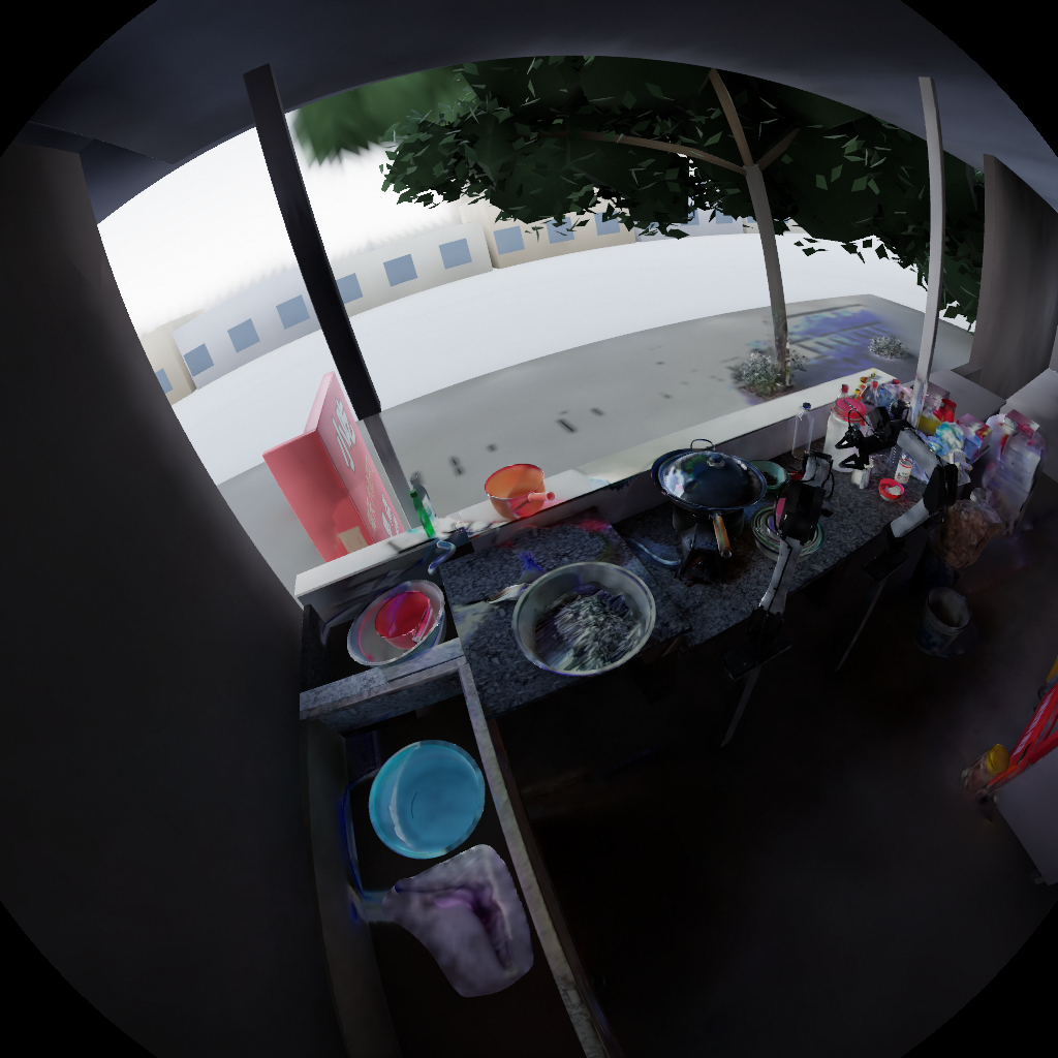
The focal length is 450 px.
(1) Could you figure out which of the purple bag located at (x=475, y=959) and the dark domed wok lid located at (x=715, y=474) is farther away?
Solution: the dark domed wok lid
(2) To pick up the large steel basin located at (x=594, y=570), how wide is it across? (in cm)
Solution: 35.0 cm
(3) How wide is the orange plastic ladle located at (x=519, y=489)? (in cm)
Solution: 18.8 cm
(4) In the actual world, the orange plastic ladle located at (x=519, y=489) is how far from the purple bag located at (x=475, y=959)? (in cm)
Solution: 139.1 cm
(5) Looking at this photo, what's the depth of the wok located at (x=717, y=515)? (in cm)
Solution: 119.4 cm
